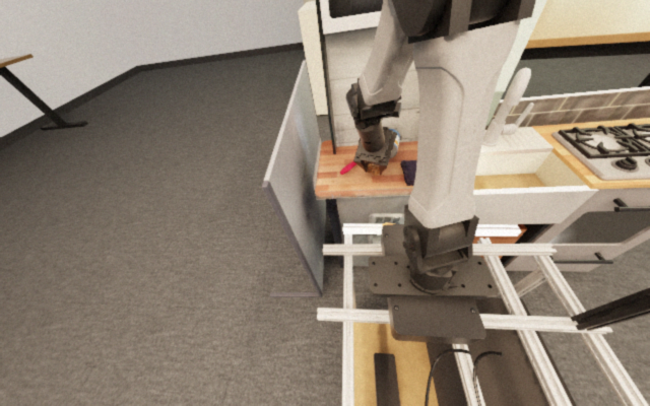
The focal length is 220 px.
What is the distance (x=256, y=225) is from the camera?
1272 mm

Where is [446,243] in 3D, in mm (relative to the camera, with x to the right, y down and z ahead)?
(158, 52, 281)

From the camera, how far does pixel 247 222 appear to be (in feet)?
4.253

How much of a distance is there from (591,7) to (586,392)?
4.569 ft

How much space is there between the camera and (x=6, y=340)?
3.315 feet

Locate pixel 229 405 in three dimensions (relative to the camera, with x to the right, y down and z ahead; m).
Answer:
(-0.334, 0.706, 0.753)

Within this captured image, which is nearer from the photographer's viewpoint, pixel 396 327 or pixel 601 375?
pixel 396 327

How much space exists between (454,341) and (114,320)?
139.8cm

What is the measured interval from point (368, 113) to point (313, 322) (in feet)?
2.717

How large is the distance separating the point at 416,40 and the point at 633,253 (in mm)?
1448

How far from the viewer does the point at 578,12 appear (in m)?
0.836

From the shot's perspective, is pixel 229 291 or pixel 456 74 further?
pixel 229 291

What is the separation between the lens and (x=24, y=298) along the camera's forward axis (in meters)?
1.147

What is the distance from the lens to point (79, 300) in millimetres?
1097

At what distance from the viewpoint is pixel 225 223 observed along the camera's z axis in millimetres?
1313

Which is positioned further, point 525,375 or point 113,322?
point 113,322

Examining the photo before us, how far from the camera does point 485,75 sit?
0.182 metres
